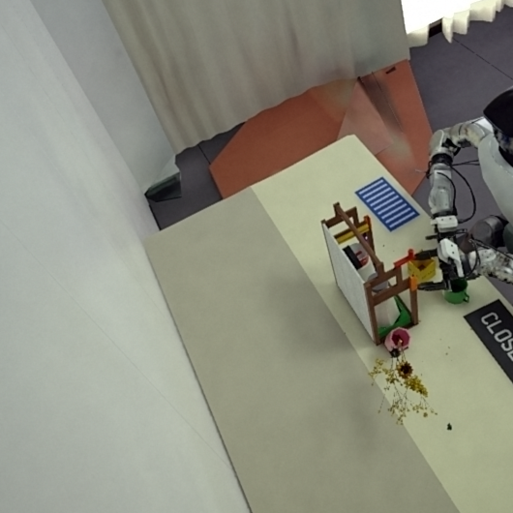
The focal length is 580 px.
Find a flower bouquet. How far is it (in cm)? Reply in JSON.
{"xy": [404, 372], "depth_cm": 121.3}
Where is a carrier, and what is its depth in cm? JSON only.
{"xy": [362, 305], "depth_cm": 137.1}
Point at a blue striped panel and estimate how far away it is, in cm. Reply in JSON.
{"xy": [379, 203], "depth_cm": 172.9}
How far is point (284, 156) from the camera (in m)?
3.038
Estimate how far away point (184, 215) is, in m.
2.954
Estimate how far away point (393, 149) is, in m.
2.901
